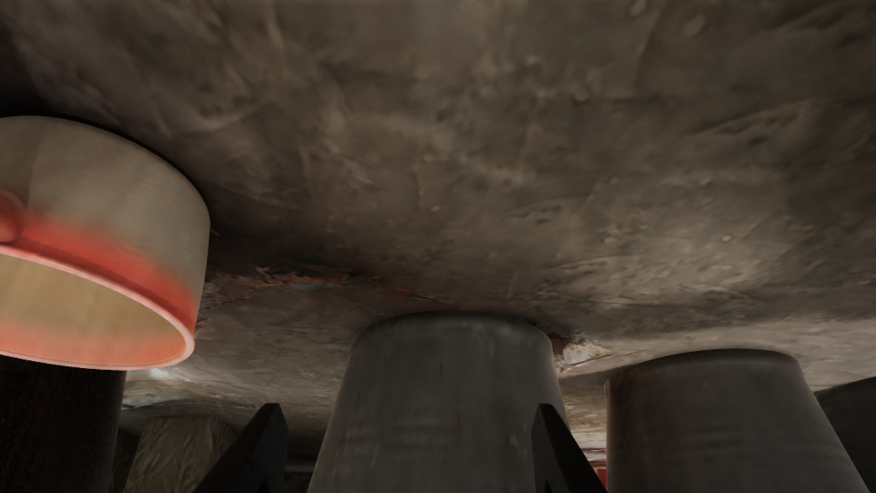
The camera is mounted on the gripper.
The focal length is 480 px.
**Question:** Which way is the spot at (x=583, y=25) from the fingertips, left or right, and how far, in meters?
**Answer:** For the spot at (x=583, y=25): 0.073 meters to the right.

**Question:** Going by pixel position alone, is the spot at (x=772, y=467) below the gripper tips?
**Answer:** Yes.

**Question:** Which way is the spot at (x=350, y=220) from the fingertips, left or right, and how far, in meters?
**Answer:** For the spot at (x=350, y=220): 0.057 meters to the left.

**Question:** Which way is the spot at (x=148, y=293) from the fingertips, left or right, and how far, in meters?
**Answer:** For the spot at (x=148, y=293): 0.145 meters to the left.

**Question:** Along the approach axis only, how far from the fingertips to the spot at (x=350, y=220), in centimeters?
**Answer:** 21.8 centimeters along the approach axis.

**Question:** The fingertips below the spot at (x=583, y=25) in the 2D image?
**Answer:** Yes.

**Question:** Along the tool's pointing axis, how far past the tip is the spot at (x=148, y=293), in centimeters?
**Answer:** 11.7 centimeters from the fingertips.

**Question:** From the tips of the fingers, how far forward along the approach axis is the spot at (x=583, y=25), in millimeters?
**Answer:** 172 millimeters in the pointing direction.

